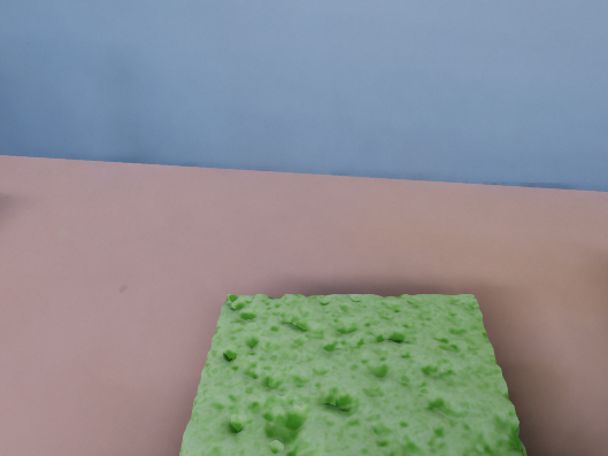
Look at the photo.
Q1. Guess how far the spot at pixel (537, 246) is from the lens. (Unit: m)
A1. 0.186 m

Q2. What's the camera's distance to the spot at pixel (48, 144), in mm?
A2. 493 mm

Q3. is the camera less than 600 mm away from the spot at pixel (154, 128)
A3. yes

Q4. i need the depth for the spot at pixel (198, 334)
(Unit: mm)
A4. 159 mm

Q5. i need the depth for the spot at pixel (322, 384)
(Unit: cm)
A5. 11.6 cm

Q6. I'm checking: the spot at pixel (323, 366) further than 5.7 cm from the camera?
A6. yes

